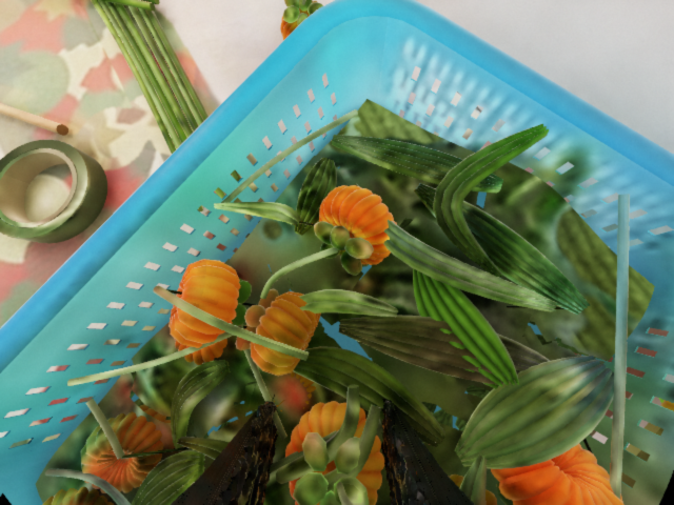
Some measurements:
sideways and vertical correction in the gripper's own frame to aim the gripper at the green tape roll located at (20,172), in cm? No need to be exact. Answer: 19 cm left, 9 cm up
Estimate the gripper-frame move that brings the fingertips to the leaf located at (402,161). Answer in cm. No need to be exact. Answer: 3 cm right, 9 cm up, 5 cm forward
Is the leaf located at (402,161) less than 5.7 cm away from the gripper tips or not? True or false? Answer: false
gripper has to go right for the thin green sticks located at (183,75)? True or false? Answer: false
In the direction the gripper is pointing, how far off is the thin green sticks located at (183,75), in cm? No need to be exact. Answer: about 13 cm
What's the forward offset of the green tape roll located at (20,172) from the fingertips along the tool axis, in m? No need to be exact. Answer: about 0.09 m
